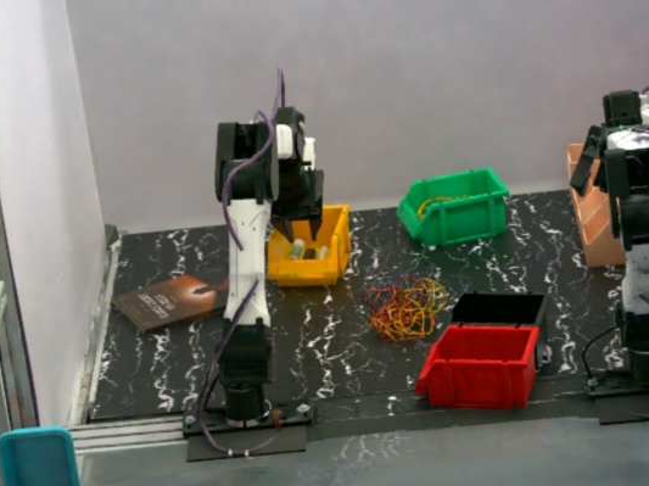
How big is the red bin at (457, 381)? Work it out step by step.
Real size: about 17.1 cm
Opposite edges: (425, 365), (535, 369)
Size in pixels = sqrt((535 - 425)^2 + (369 - 365)^2) = 110 px
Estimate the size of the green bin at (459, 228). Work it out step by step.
Real size: about 18.9 cm
Opposite edges: (400, 219), (503, 199)
Size in pixels = sqrt((503 - 400)^2 + (219 - 199)^2) = 105 px
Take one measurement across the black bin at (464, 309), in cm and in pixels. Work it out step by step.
Real size: about 15.9 cm
Opposite edges: (453, 306), (547, 331)
Size in pixels = sqrt((547 - 453)^2 + (331 - 306)^2) = 97 px
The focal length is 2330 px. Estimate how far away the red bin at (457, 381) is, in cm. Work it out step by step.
Distance = focal length * real size / size in pixels = 2330 * 17.1 / 110 = 362.2 cm
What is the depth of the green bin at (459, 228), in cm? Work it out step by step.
Distance = focal length * real size / size in pixels = 2330 * 18.9 / 105 = 419.4 cm
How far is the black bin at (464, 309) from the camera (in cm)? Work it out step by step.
Distance = focal length * real size / size in pixels = 2330 * 15.9 / 97 = 381.9 cm
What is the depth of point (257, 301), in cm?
354.7
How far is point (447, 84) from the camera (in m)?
4.194
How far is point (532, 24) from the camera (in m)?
4.154
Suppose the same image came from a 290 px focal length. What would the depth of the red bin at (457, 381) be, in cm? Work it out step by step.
Distance = focal length * real size / size in pixels = 290 * 17.1 / 110 = 45.1 cm
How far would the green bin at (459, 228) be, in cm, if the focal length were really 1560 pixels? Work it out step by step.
Distance = focal length * real size / size in pixels = 1560 * 18.9 / 105 = 280.8 cm
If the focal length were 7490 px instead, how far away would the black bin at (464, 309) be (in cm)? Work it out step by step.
Distance = focal length * real size / size in pixels = 7490 * 15.9 / 97 = 1227.7 cm
